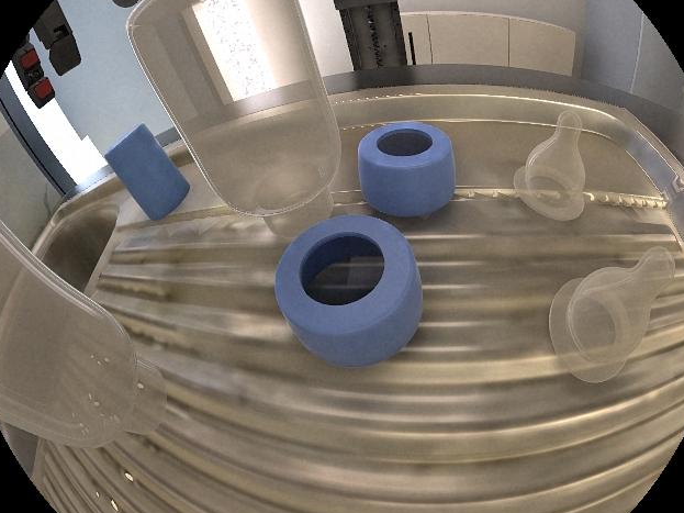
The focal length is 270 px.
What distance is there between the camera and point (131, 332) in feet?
0.358

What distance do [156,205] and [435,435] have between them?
0.654 feet

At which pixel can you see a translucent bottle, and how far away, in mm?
[259, 106], 60 mm

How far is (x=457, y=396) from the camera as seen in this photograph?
6.6 cm

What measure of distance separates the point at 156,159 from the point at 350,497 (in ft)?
0.659

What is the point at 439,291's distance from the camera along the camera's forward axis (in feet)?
0.279

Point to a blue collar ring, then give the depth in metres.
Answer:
[357, 276], 0.069 metres

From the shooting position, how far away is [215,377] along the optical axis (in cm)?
8.5

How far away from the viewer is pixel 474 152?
0.124 meters

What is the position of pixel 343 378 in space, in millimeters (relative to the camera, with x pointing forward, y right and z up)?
(78, 0, -38)

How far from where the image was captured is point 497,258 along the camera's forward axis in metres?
0.089

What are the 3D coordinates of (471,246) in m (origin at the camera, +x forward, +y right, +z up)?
(0.093, 0.049, 0.004)

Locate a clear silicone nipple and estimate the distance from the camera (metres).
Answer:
[560,171], 0.077 metres

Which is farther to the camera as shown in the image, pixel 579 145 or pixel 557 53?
pixel 557 53

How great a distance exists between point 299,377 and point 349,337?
34 mm

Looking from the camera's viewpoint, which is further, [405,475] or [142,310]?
[142,310]

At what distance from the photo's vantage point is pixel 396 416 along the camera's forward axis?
0.065m

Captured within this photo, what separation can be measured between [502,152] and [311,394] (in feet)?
0.483

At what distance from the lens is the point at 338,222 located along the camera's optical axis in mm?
81

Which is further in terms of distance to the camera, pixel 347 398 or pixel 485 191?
pixel 485 191
